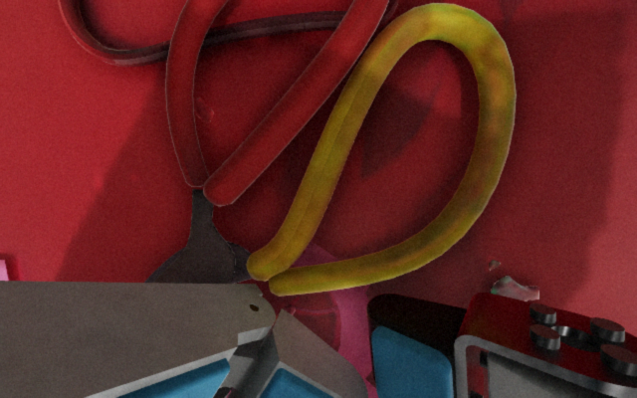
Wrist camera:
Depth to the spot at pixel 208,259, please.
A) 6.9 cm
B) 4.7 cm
A
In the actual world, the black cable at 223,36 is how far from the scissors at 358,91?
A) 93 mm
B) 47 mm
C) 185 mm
B
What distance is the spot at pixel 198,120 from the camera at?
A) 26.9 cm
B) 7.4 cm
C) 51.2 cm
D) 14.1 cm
B
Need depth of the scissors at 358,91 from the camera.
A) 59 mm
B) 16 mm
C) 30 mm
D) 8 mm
A
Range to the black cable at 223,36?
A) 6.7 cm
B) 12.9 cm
A
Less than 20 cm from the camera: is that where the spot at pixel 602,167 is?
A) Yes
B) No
A
